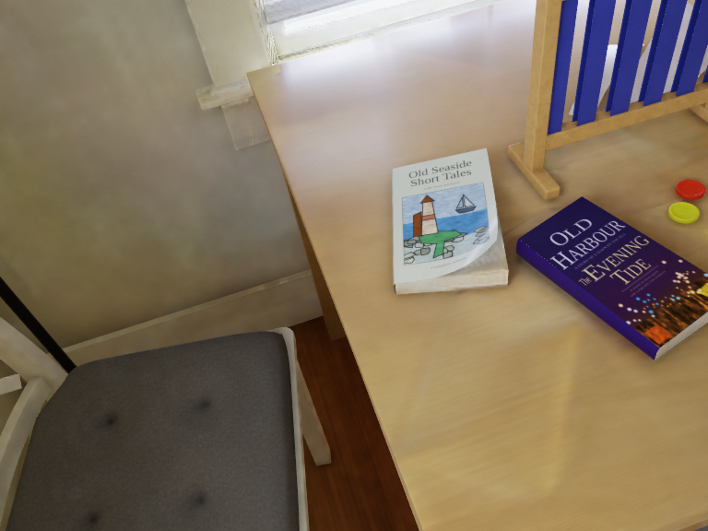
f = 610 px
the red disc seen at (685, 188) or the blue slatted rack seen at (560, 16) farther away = the red disc
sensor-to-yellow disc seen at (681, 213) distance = 27.2in
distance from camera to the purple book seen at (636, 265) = 24.5in
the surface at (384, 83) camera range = 38.6in
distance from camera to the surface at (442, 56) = 39.9in
